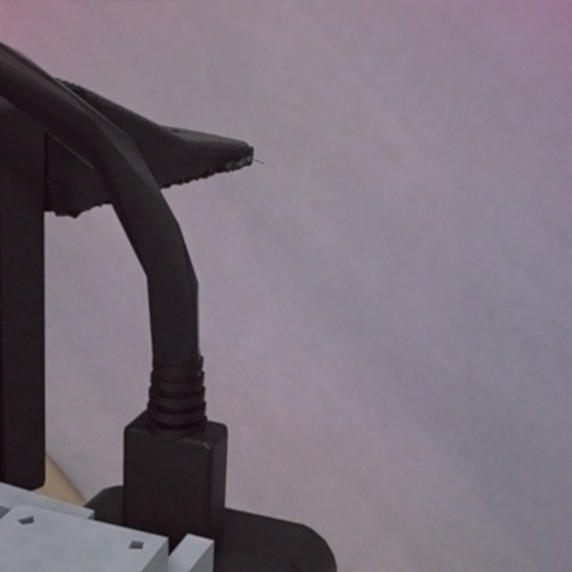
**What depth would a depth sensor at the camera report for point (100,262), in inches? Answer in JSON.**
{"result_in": 19.1}

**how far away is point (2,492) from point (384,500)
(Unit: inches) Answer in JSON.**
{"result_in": 11.2}

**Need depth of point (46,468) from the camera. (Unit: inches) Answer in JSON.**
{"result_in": 23.5}

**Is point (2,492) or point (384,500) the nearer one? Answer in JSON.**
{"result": "point (2,492)"}

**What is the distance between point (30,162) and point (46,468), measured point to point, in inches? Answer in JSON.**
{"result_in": 18.1}

